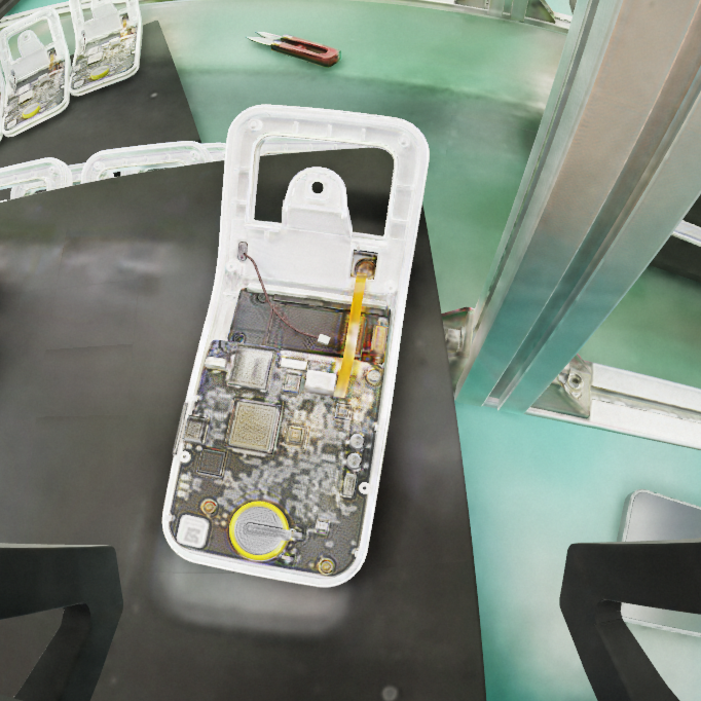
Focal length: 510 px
Is pixel [369, 132] set back farther from the camera than the aluminium upright post @ [584, 206]? Reply YES or NO.
Answer: YES
Please give distance of the aluminium upright post @ [584, 206] from pixel [369, 132].
Answer: 0.092 metres
Is pixel [228, 299] farther from the camera than pixel [541, 540]? Reply YES or NO.
Answer: NO
Depth of pixel [116, 285] from the viewer?
Answer: 0.212 metres
Say the depth of pixel [337, 374].
Answer: 0.187 metres
How far is pixel [393, 667] from where the picture was taken?
Answer: 0.153 metres
